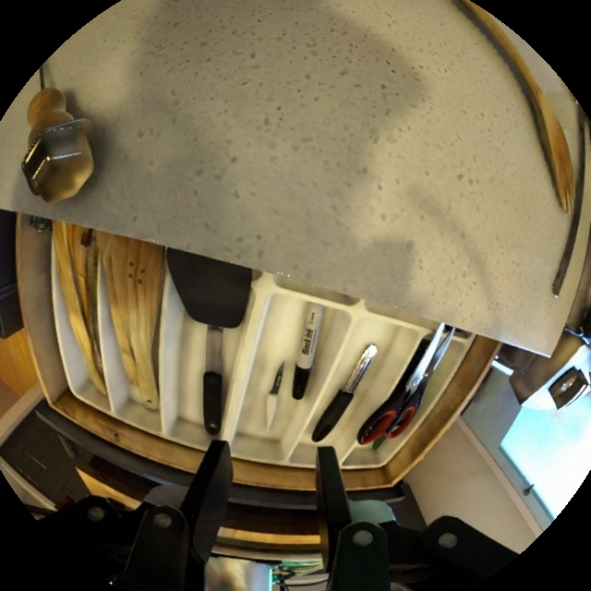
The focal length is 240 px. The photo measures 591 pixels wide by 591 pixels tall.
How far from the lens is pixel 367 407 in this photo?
11.76 inches

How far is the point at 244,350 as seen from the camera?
23.5 cm

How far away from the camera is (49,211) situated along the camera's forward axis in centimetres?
7.7

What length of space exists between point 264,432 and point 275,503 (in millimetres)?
121

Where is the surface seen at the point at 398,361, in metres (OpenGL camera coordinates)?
(0.129, -0.083, -0.269)

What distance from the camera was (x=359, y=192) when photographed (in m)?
0.091

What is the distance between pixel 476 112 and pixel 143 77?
180mm

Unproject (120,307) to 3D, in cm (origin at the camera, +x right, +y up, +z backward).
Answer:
(-19.1, -1.3, -20.9)

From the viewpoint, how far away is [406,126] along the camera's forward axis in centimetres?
8.2

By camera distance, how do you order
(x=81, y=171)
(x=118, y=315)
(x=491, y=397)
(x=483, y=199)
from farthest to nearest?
(x=491, y=397) > (x=118, y=315) > (x=483, y=199) > (x=81, y=171)

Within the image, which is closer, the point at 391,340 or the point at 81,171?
the point at 81,171

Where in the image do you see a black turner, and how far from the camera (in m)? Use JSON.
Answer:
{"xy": [207, 294], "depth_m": 0.222}

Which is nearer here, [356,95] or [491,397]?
[356,95]

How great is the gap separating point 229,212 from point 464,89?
0.493 ft

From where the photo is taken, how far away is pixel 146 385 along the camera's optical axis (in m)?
0.276

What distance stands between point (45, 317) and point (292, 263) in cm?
38.0

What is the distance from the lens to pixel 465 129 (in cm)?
8.1

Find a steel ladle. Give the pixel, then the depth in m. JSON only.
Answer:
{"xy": [561, 268], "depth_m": 0.109}

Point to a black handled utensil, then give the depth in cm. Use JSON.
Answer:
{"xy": [333, 413], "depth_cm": 30.5}

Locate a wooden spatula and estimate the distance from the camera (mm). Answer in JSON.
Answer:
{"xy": [141, 262], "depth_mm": 191}

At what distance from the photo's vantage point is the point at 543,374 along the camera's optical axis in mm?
158
